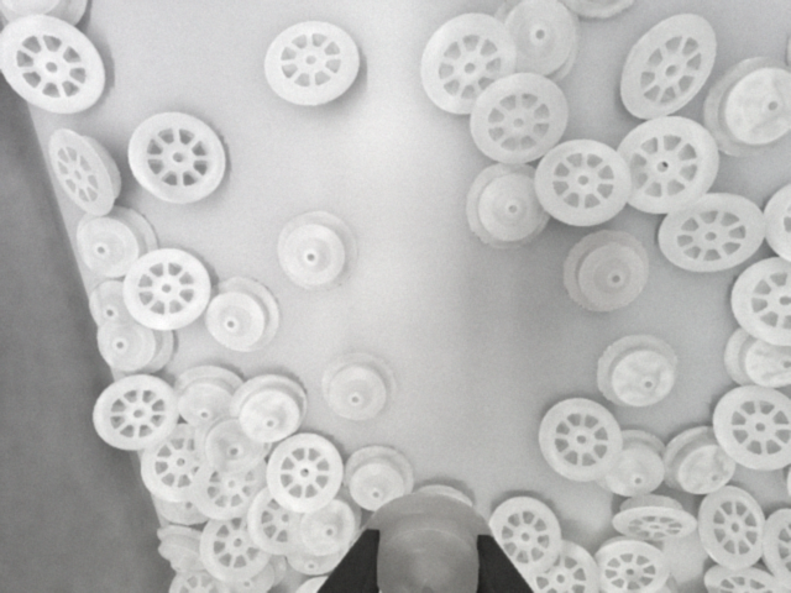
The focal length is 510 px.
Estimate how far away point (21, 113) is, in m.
0.172
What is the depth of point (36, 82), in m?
0.162
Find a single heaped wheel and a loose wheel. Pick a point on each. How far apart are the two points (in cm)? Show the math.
Single heaped wheel: pixel (633, 521), depth ≈ 19.0 cm
Loose wheel: pixel (621, 370), depth ≈ 17.6 cm
Offset across the image ≈ 5.9 cm
Depth offset = 19.0 - 17.6 = 1.4 cm
Total distance = √(offset across the image² + depth offset²) = √(5.9² + 1.4²) = 6.1 cm
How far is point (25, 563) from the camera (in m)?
0.154
